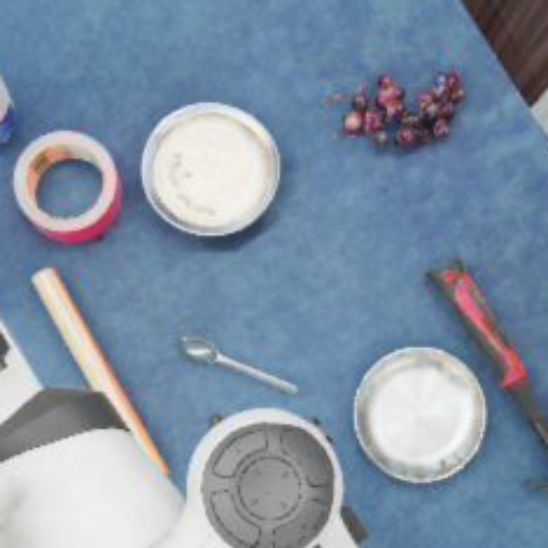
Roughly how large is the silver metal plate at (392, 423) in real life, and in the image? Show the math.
Real span: about 13.9 cm
Edge pixels: (419, 347), (419, 482)
Apparent span = 482 - 347 = 135 px
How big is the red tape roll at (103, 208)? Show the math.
Real span: about 10.9 cm
Edge pixels: (28, 144), (109, 226)
Apparent span = sqrt((109 - 28)^2 + (226 - 144)^2) = 115 px
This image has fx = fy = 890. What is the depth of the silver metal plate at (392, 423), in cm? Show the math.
Depth = focal length * real span / apparent span = 890 * 13.9 / 135 = 91.6 cm
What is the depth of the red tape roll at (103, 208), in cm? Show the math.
Depth = focal length * real span / apparent span = 890 * 10.9 / 115 = 84.4 cm
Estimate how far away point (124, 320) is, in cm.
90.9
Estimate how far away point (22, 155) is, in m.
0.87
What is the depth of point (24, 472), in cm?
45.4
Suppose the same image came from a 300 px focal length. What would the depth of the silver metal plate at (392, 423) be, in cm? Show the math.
Depth = focal length * real span / apparent span = 300 * 13.9 / 135 = 30.9 cm
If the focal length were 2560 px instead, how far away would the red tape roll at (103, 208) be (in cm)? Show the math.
Depth = focal length * real span / apparent span = 2560 * 10.9 / 115 = 242.6 cm
